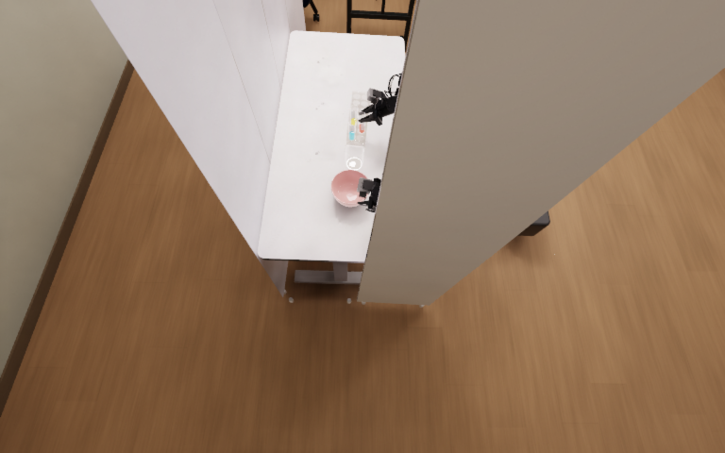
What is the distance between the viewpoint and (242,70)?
3.344 feet

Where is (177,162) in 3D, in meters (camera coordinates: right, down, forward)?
(-1.186, -0.410, 2.212)

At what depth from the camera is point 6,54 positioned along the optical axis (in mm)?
1599

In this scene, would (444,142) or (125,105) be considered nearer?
(444,142)

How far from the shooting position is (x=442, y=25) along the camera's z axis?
397mm

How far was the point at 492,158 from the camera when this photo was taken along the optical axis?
62.6 cm

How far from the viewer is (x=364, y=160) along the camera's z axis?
4.692ft

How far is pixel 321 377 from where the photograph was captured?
1746 mm

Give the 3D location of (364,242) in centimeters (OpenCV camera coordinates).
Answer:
(0.9, 5.8, 128.5)

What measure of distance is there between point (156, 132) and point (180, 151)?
0.788 feet

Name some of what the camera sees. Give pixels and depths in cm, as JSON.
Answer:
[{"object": "clear beaker", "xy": [353, 150], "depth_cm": 139.4}]

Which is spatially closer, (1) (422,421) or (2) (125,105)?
(1) (422,421)

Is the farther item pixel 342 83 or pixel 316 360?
pixel 316 360

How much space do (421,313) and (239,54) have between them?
149.6 cm

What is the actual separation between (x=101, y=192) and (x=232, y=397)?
1.482 m

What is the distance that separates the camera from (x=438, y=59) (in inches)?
17.31

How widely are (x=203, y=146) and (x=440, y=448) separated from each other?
5.533 ft

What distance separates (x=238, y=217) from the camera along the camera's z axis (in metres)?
1.008
